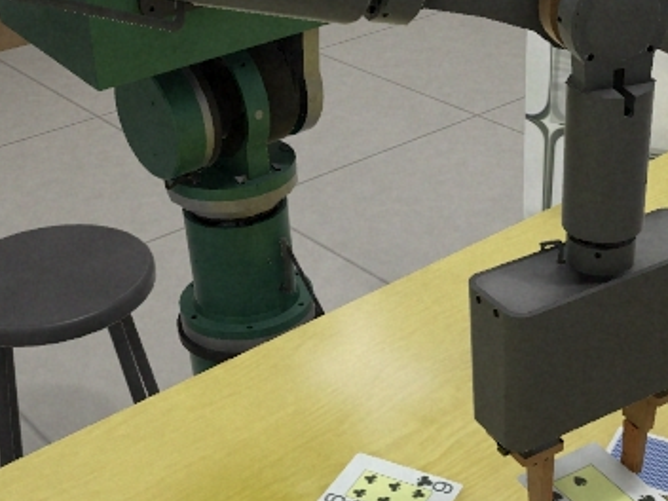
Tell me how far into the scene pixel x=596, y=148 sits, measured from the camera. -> 53.1 cm
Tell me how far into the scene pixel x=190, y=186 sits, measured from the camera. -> 103.1 cm
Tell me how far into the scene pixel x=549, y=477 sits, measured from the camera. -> 62.9 cm
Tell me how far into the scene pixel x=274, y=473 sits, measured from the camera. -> 82.6 cm
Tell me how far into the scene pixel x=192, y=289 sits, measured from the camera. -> 116.6 cm
